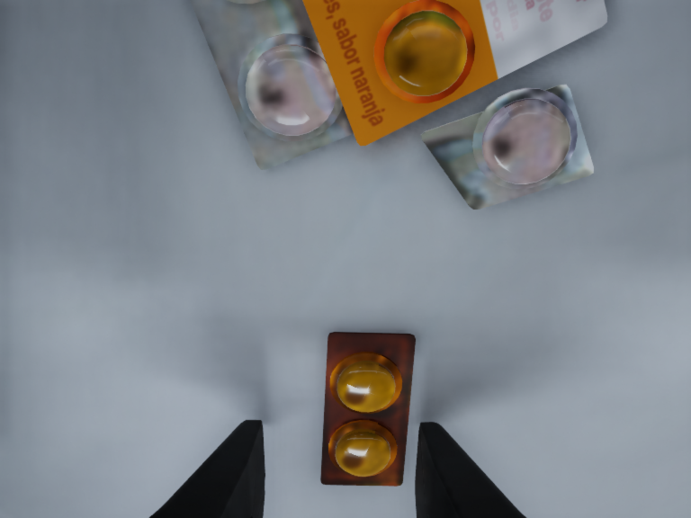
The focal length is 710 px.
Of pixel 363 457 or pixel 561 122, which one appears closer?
pixel 561 122

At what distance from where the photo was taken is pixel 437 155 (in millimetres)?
100

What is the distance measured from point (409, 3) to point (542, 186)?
3.3 cm

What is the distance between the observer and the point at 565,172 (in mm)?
101

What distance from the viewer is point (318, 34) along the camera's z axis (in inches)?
3.54

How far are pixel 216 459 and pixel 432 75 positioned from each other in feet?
0.187

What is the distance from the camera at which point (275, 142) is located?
0.326 feet

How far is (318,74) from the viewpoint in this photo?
0.092 meters

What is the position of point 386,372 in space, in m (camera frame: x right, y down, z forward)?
(0.007, 0.018, 0.114)

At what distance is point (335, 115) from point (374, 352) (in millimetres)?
40

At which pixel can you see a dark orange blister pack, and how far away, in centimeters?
(379, 456), 12.1 centimeters

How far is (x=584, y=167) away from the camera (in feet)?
0.331

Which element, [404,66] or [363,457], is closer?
[404,66]

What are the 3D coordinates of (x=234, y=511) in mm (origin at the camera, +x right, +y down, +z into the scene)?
(-13, 31, 86)

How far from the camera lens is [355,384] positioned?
0.114 m

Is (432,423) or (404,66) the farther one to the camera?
(432,423)

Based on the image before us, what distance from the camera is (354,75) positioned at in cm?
9.2

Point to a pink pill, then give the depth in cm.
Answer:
(537,146), 9.6 cm

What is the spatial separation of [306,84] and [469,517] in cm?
5.6
